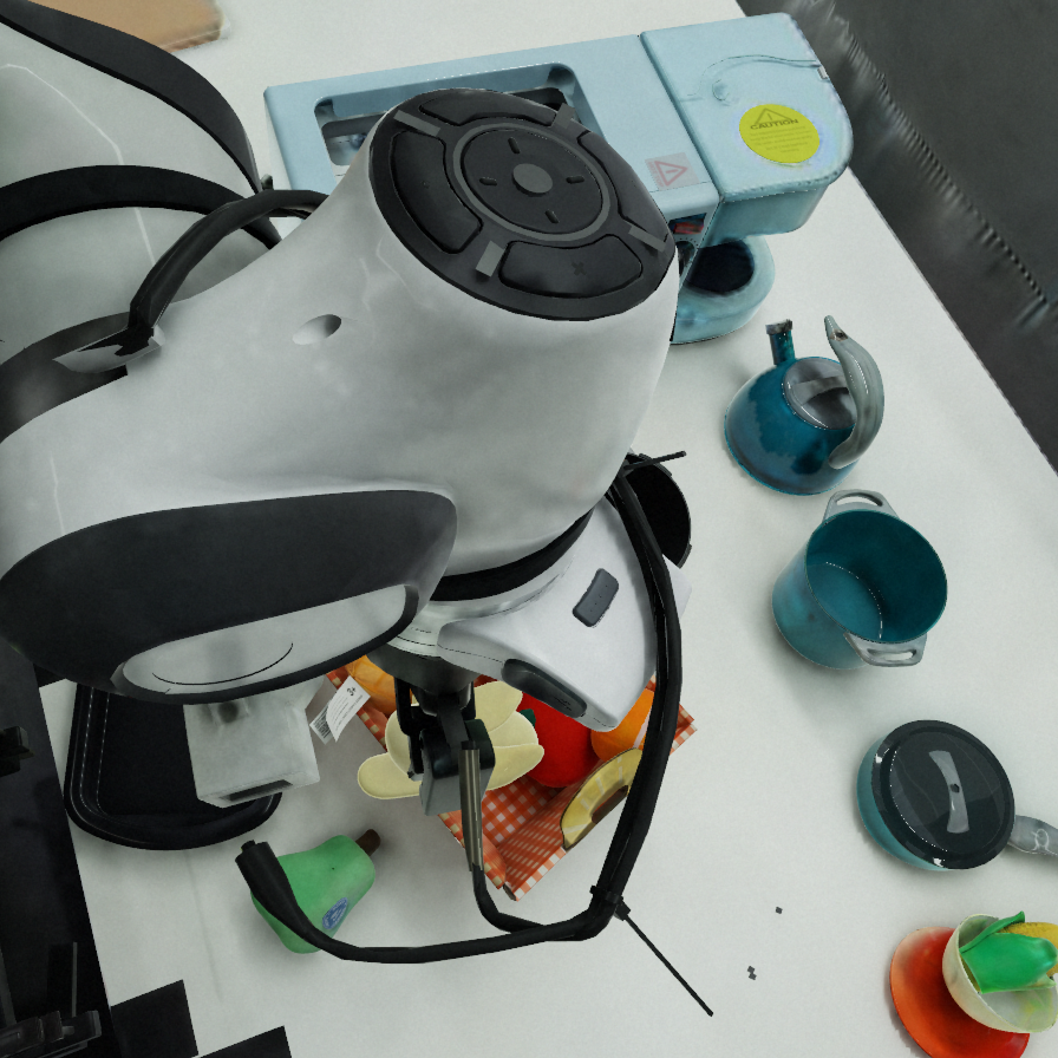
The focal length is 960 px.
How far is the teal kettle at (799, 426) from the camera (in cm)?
81.6
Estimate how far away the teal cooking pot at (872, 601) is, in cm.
76.9
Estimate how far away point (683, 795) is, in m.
0.752
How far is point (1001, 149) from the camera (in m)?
1.313
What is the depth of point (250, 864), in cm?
30.8
